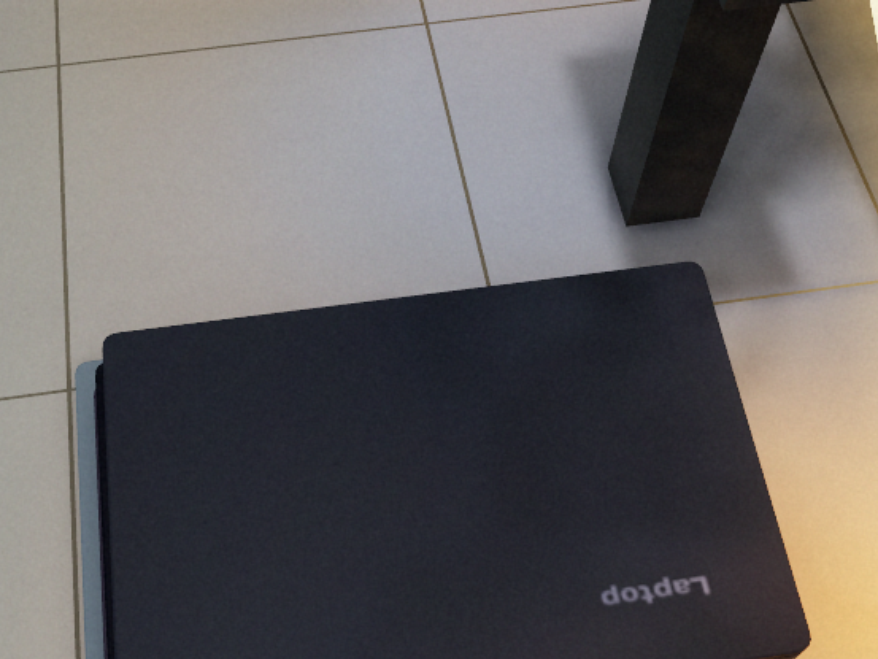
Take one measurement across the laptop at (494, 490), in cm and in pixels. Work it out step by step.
Physical size ≈ 37.1 cm
Endpoints: (109, 551), (755, 449)
Size in pixels = √((755 - 109)² + (551 - 449)²) = 654 px
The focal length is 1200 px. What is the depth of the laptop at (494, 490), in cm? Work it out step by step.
Depth = focal length × physical size / size in pixels = 1200 × 37.1 / 654 = 68.1 cm
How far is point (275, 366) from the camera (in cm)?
71.6
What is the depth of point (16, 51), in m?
0.968
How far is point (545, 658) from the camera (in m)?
0.631
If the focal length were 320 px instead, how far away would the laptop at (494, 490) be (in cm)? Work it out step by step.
Depth = focal length × physical size / size in pixels = 320 × 37.1 / 654 = 18.2 cm
